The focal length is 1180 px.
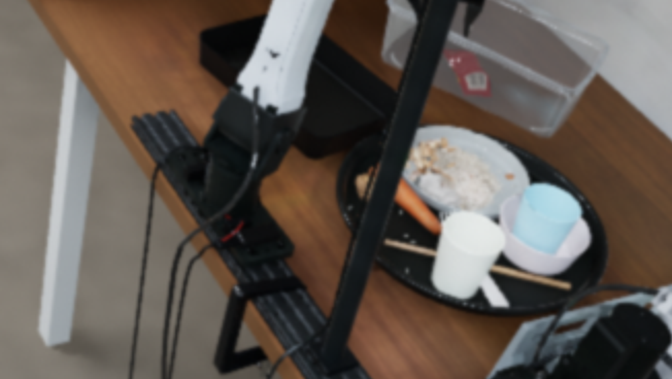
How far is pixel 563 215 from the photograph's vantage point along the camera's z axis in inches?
58.01

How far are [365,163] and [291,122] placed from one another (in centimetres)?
26.1

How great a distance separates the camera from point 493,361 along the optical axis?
1338mm

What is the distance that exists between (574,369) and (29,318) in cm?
144.6

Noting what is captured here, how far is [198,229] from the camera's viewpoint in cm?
134.7

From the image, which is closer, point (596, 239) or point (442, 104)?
point (596, 239)

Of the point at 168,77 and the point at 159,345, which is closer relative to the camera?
the point at 168,77

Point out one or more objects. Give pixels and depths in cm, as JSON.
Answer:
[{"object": "white cup", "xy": [456, 258], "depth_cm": 134.9}, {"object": "long orange scrap", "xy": [411, 204], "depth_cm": 149.0}, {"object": "blue cup", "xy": [547, 225], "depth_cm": 141.6}]

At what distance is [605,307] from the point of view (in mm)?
1308

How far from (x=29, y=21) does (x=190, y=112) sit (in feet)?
5.033

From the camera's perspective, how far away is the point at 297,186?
1501 millimetres

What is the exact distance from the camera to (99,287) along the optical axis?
231.6cm

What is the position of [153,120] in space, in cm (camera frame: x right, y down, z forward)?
(-23.1, -8.7, 150.8)

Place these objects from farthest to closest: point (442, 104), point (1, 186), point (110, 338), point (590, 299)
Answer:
1. point (1, 186)
2. point (110, 338)
3. point (442, 104)
4. point (590, 299)

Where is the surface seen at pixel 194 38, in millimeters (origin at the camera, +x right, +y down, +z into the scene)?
(-202, -217, 1709)

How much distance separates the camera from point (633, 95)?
185.2 centimetres

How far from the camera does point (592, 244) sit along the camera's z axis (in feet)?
5.044

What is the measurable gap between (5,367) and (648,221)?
1.165 metres
